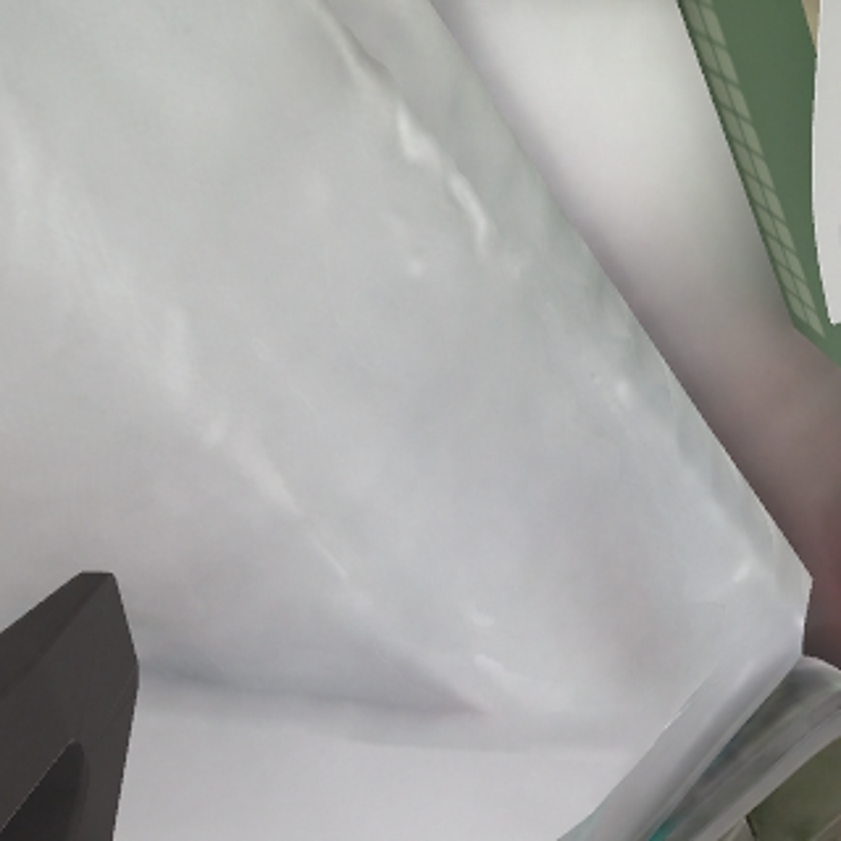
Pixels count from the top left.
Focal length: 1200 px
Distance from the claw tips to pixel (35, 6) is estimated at 11 cm.
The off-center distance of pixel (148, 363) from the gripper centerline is 5 cm left.
